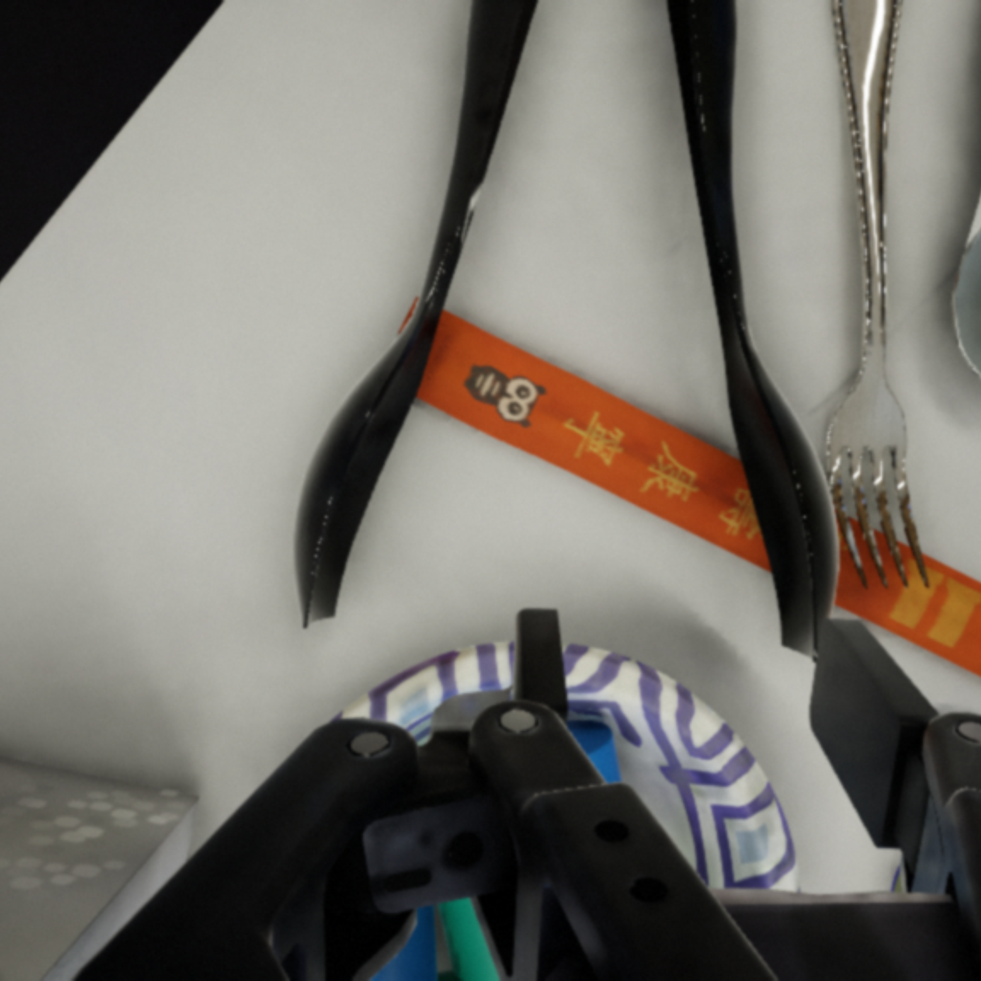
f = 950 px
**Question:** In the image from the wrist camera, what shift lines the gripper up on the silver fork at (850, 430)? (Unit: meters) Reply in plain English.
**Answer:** To face the silver fork head-on, the hand should translate 0.073 metres to the right and 0.011 metres up.

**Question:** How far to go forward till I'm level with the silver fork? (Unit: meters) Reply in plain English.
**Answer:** In the pointing direction, the distance still to close between the jaws and the silver fork is 0.126 metres.

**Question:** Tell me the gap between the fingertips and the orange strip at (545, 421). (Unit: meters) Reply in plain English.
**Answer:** Right now, the orange strip at (545, 421) is 0.126 metres from the gripper tips.

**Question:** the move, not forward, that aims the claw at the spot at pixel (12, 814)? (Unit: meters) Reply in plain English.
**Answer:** The sideways and vertical offset from the gripper's axis to the spot at pixel (12, 814) is 0.162 metres to the left and 0.075 metres down.

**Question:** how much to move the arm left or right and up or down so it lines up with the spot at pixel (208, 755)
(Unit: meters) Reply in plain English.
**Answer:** Aligning the claw with the spot at pixel (208, 755) in the gripper frame takes 0.123 metres to the left and 0.081 metres down.

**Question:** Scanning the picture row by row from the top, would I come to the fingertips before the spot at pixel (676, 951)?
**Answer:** Yes.

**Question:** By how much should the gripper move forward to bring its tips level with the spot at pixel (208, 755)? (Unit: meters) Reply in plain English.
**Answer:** Along where the gripper points, the separation between its tips and the spot at pixel (208, 755) is 0.100 metres.

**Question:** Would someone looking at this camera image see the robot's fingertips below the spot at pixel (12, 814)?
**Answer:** No.

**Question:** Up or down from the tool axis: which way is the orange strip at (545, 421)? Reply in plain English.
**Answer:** For pointing at the orange strip at (545, 421), the required vertical shift in gripper coordinates is up.

